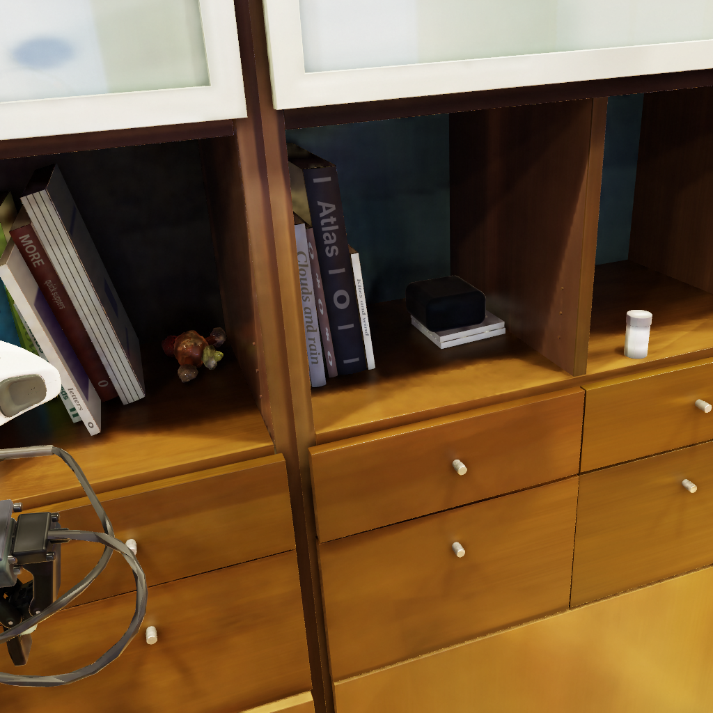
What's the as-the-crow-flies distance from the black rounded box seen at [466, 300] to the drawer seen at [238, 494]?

41.3 cm

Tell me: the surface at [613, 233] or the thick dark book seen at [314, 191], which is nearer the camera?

The thick dark book seen at [314, 191]

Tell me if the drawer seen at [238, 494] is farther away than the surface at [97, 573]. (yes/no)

Yes

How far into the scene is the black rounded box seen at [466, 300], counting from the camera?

98.3 cm

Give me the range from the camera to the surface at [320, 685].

94.7 cm

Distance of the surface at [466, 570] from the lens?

92.8 cm

